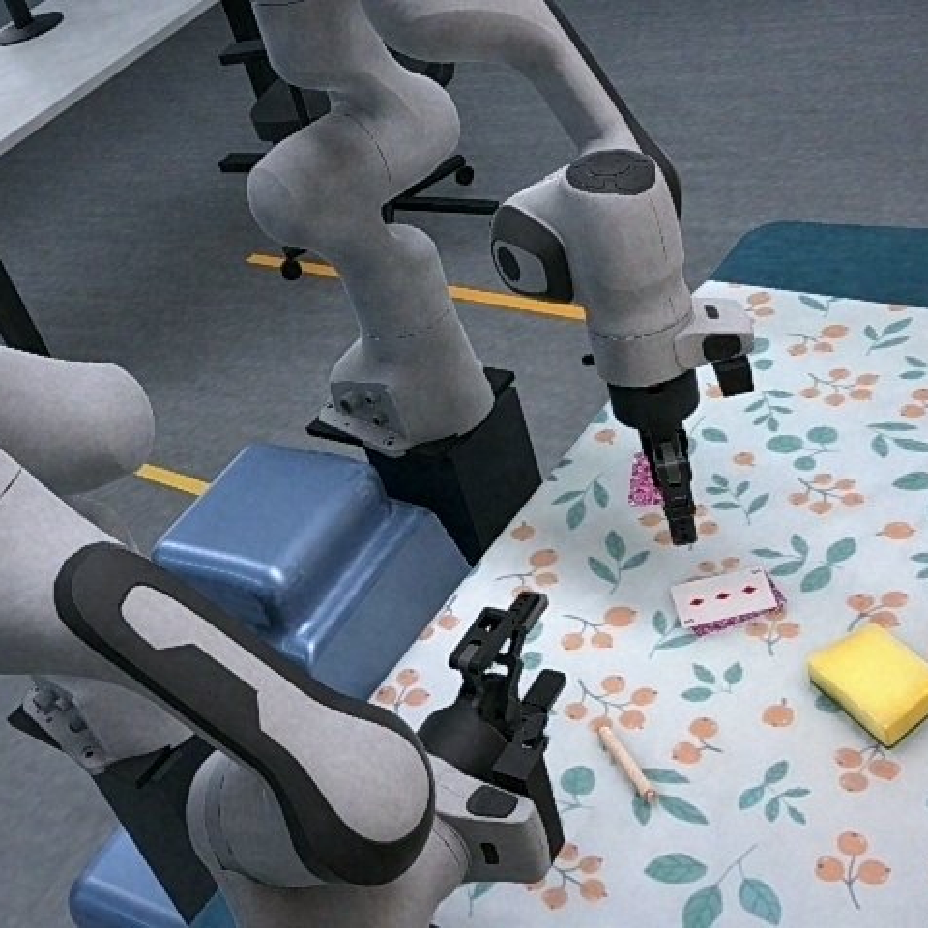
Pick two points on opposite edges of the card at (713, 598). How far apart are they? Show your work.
Physical size ≈ 8.6 cm
Endpoints: (676, 607), (769, 585)
Size in the image = sqrt((769 - 676)^2 + (607 - 585)^2) = 96 px
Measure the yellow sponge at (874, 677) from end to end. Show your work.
Physical size ≈ 9.4 cm
Endpoints: (835, 642), (923, 721)
Size in the image = sqrt((923 - 835)^2 + (721 - 642)^2) = 118 px
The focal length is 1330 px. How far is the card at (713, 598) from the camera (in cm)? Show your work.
Depth = focal length * physical size / size in the image = 1330 * 8.6 / 96 = 119.1 cm
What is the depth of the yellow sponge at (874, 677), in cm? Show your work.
Depth = focal length * physical size / size in the image = 1330 * 9.4 / 118 = 105.9 cm
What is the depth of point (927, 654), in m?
1.11
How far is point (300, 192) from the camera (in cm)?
132.6
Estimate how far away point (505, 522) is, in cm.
163.6
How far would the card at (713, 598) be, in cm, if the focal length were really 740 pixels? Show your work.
Depth = focal length * physical size / size in the image = 740 * 8.6 / 96 = 66.3 cm
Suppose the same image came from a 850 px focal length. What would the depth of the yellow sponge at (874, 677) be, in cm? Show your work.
Depth = focal length * physical size / size in the image = 850 * 9.4 / 118 = 67.7 cm
